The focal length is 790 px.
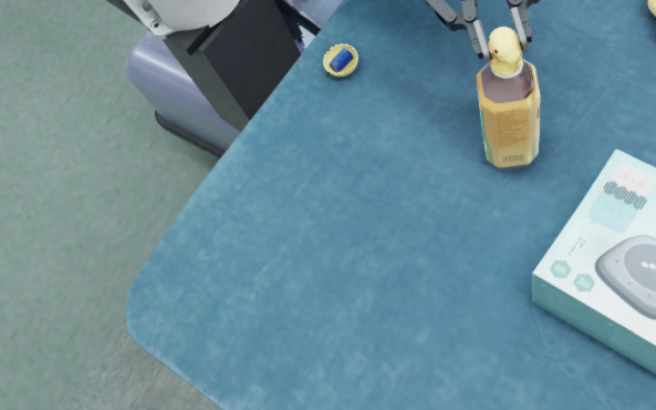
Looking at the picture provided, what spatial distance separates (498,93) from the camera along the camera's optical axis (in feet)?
2.594

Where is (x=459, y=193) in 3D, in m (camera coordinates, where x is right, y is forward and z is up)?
(0.155, 0.933, 0.014)

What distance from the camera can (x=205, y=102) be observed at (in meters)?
1.517

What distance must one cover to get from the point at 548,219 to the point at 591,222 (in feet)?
0.357

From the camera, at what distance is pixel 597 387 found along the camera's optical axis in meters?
0.813

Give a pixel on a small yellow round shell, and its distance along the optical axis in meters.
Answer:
(326, 62), 1.039 meters

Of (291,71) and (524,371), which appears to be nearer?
(524,371)

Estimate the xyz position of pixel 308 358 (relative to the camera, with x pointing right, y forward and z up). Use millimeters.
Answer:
(-23, 900, -174)

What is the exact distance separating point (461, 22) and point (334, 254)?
0.321 m

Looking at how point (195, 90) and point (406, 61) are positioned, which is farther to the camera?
point (195, 90)

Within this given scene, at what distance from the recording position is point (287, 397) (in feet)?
2.914

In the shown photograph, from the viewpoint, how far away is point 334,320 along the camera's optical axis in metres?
0.909

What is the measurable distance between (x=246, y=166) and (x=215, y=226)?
89mm

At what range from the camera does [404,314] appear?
2.927 ft

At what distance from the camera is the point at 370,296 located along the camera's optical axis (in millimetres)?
910

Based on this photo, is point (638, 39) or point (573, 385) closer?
point (573, 385)

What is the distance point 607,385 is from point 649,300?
0.116 meters

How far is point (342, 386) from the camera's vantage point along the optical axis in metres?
0.878
